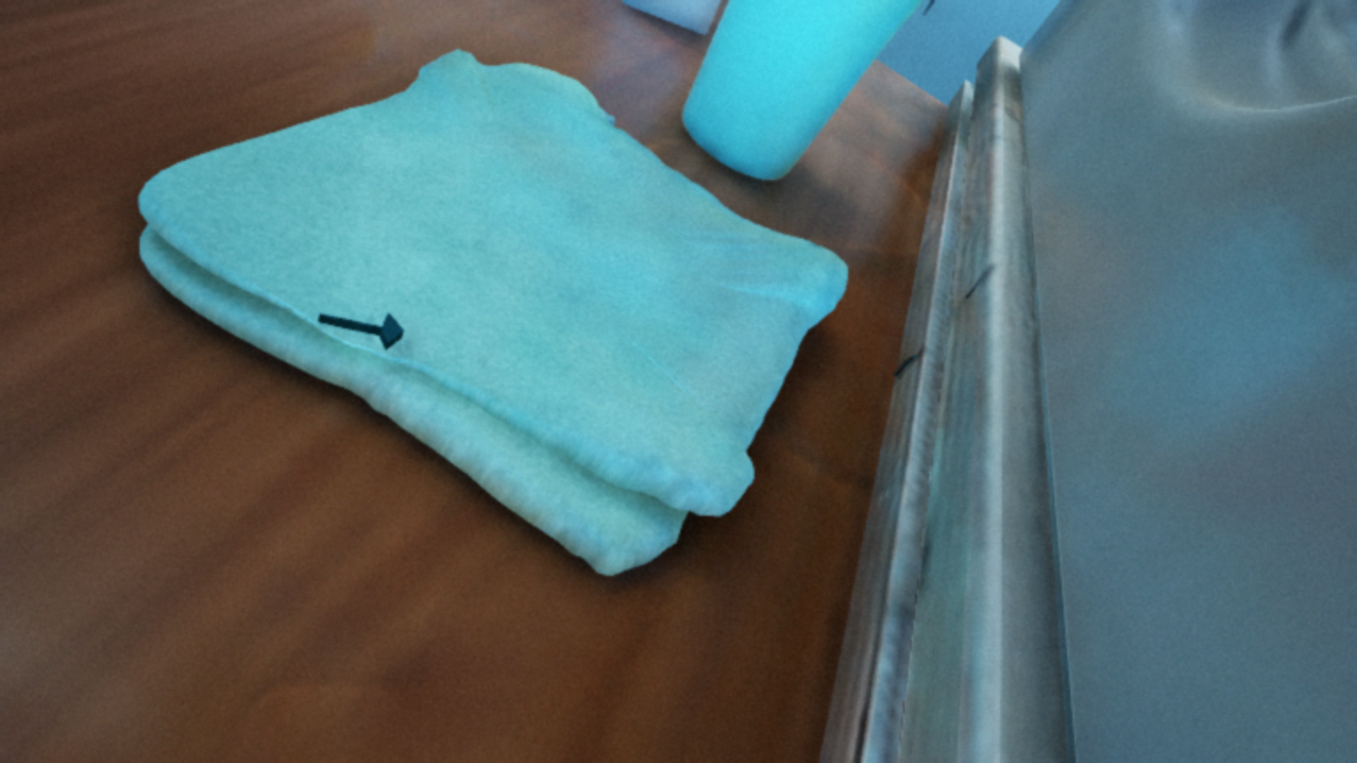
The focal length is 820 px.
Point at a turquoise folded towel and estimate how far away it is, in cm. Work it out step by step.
Position in the image: (606, 375)
Edges: (282, 129), (754, 434)
Apparent span = sqrt((754 - 282)^2 + (434 - 129)^2) = 562 px
True span ≈ 10.2 cm
Distance from the camera = focal length * true span / apparent span = 820 * 10.2 / 562 = 14.9 cm
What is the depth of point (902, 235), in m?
0.272
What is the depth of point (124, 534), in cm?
10.1
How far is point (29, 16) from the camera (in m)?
0.155
